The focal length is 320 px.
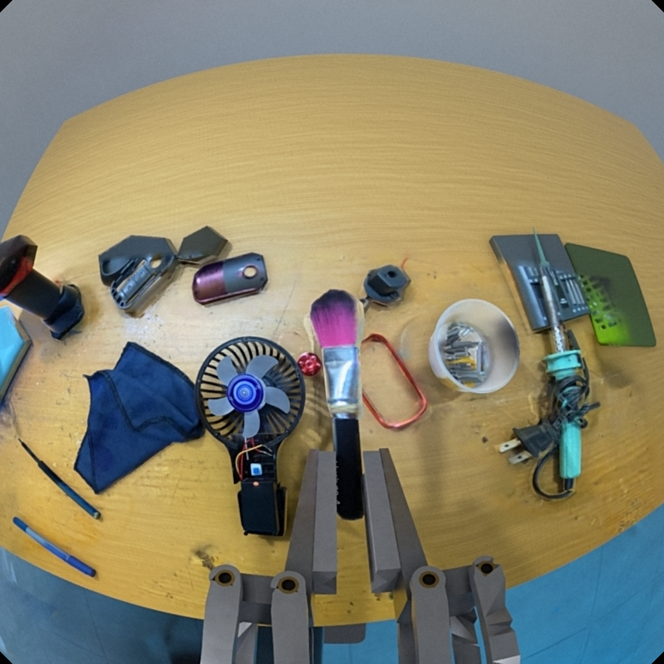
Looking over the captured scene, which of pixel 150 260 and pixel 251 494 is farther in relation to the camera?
pixel 150 260

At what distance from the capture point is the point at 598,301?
0.248 meters

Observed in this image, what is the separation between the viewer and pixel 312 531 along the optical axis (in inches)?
3.63

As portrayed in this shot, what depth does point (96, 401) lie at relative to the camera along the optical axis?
219mm

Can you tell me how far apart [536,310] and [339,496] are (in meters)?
0.226

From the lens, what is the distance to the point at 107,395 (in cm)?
21.9

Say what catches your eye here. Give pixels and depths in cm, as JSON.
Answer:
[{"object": "black handheld fan", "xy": [266, 509], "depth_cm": 18.2}, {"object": "translucent plastic cup", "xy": [507, 356], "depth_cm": 21.5}, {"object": "makeup brush", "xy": [327, 320], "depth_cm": 15.2}, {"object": "dark blue cloth", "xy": [156, 401], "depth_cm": 21.9}, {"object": "soldering iron", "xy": [543, 437], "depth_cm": 19.9}]

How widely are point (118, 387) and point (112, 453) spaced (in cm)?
5.6

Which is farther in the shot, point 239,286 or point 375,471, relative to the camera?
point 239,286

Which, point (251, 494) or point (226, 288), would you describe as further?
point (226, 288)

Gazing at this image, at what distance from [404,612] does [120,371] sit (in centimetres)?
26.1

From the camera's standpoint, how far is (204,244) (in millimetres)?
248

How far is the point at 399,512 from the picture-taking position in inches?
3.92

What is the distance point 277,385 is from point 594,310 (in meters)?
0.312

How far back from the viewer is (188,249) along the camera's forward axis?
0.811ft

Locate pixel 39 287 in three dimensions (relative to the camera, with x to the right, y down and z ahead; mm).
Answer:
(-254, -38, 190)

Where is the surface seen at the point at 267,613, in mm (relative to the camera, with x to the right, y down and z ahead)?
(-19, 85, 68)

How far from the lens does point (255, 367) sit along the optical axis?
197mm
